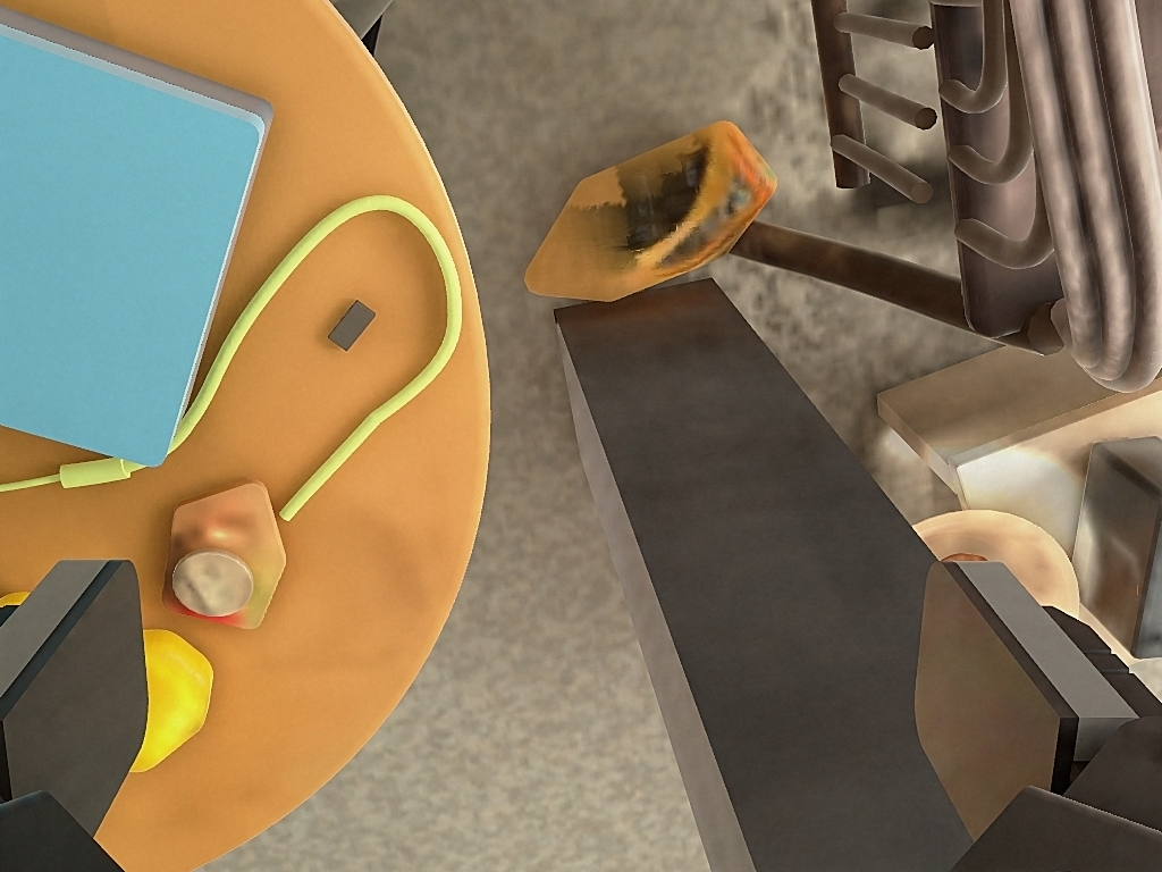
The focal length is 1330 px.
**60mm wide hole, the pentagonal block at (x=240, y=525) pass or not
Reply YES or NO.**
YES

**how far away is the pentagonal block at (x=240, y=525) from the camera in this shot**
~342mm

